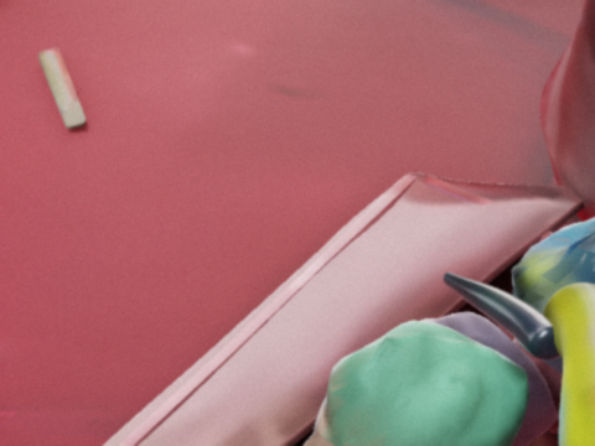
Query: depth of the spot at pixel (x=263, y=442)
[cm] No need to be exact.
Result: 50cm.
Query: Which of the spot at pixel (x=586, y=379) and the small rectangular stick at (x=70, y=107) is at the greater distance from the camera?
Result: The small rectangular stick at (x=70, y=107).
Query: So is the spot at pixel (x=439, y=207) further from the camera than 100cm, would you say?
Result: No.
Query: what depth is the spot at pixel (x=279, y=402) at
[cm] No need to be exact.
Result: 51cm.
